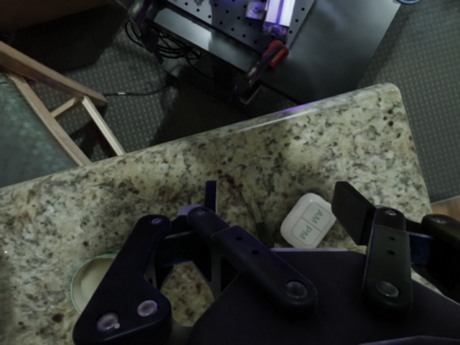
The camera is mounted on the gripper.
<question>How far left/right must the TCP travel to sit in line with the surface at (x=52, y=249)?</question>
<answer>left by 22.5 centimeters</answer>
<question>How far left/right must the TCP travel to sit in line with the surface at (x=408, y=158)?</question>
<answer>right by 17.9 centimeters</answer>
<question>How far left/right must the TCP travel to sit in line with the surface at (x=139, y=208)?</question>
<answer>left by 12.8 centimeters</answer>
<question>So how far away from us is the surface at (x=408, y=158) in this picture?</question>
<answer>approx. 29.6 centimeters</answer>
<question>How far does the surface at (x=139, y=208) lie from the point of view of this shot?</question>
<answer>approx. 29.1 centimeters</answer>
<question>Question for the scene: gripper goes 21 centimeters ahead in its facing direction — is the surface at (x=52, y=249) still beyond it?</question>
<answer>no</answer>
